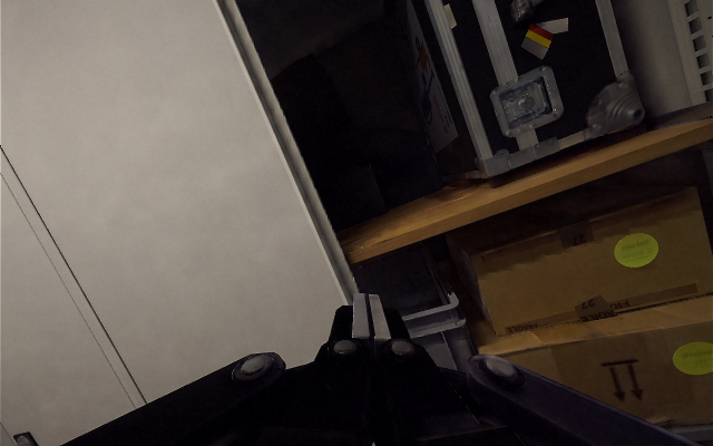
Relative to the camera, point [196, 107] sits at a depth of 0.373 m.
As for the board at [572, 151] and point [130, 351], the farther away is point [130, 351].
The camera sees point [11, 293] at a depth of 0.560 m.
